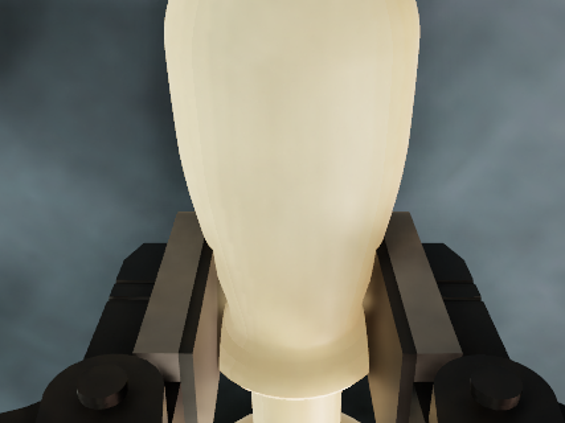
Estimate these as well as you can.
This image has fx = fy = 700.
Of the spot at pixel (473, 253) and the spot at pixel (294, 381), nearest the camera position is the spot at pixel (294, 381).
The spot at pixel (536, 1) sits 4.3 inches from the camera.
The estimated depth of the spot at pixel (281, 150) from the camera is 3.1 inches.
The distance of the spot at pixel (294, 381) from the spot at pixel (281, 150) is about 1.5 inches.
